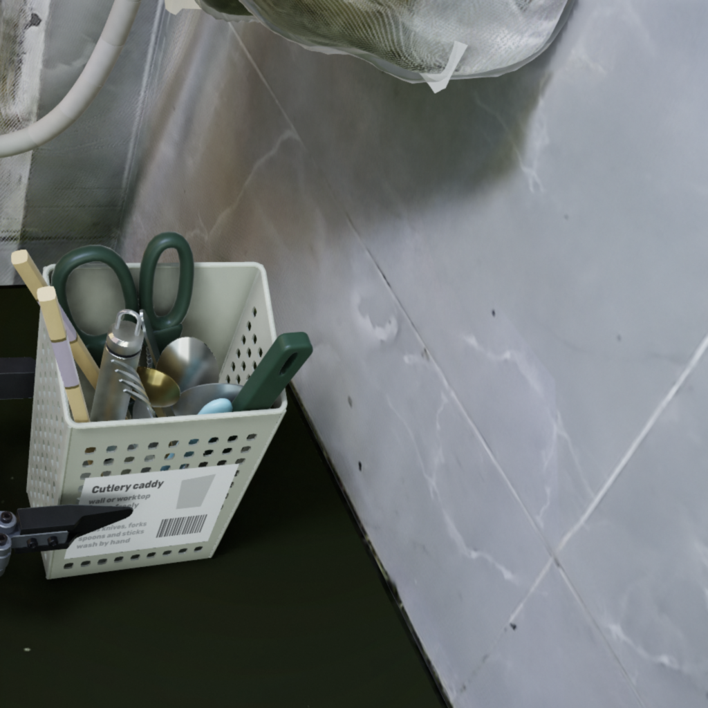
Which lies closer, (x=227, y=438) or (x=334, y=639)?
(x=227, y=438)

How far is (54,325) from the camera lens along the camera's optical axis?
484 mm

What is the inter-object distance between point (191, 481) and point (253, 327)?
0.289 feet

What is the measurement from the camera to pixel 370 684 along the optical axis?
65.5 centimetres

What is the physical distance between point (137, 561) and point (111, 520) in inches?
2.84

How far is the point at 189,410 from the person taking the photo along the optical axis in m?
0.612

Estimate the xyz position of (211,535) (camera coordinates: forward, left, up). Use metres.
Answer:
(0.664, 0.081, -0.103)

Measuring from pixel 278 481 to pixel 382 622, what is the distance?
11.4 cm

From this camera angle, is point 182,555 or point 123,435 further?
point 182,555

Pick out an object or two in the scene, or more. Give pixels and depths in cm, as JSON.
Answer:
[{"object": "green handled kitchen knife", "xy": [265, 378], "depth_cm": 57.3}, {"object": "wooden chopstick", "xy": [64, 359], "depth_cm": 50.6}, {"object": "white hose", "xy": [90, 88], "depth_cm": 83.1}, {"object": "steel fork", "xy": [144, 411], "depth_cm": 59.0}]

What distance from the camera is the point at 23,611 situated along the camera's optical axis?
0.622 m

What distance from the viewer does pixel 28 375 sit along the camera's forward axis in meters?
0.629

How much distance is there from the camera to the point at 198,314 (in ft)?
2.055

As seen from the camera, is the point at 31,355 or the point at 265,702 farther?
the point at 31,355

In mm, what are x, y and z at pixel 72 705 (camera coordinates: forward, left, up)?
(593, 143, -178)

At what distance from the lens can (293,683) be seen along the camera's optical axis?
2.102ft

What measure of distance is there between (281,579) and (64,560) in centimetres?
12.9

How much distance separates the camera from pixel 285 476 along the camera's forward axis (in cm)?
74.7
